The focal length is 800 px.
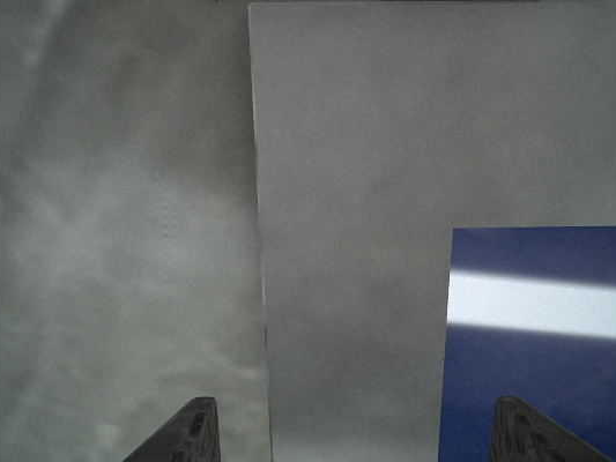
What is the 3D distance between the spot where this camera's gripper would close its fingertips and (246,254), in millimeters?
33

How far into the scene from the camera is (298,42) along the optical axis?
0.254 ft

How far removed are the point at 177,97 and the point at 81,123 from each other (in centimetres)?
1.5

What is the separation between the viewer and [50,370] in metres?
0.14

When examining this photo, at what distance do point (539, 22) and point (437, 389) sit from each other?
0.04 meters

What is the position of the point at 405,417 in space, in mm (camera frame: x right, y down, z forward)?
(12, 23, 97)

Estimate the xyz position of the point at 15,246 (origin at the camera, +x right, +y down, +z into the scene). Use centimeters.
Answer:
(-4.6, 0.2, 12.6)

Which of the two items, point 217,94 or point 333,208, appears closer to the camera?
point 333,208

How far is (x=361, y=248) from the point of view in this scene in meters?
0.09

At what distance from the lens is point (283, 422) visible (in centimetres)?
9.8

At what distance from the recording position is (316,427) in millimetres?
98

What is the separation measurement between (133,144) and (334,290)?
0.145 ft

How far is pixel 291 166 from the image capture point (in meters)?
0.08

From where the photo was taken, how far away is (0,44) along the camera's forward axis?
4.41 inches

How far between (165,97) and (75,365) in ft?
0.17

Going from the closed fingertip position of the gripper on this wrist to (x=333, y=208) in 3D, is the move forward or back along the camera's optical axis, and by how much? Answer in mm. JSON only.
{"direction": "back", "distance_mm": 22}

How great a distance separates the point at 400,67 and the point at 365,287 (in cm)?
2.5

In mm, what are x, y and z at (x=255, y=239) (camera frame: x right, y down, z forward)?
(-8, 1, 122)

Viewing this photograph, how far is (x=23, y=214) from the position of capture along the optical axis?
124mm

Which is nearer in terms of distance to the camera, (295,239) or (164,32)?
(295,239)

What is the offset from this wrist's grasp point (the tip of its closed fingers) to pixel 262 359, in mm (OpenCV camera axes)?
(-14, -6, 25)

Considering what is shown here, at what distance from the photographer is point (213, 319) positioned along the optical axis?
0.423 ft

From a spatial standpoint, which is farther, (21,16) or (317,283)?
(21,16)

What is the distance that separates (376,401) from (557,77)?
0.04 metres
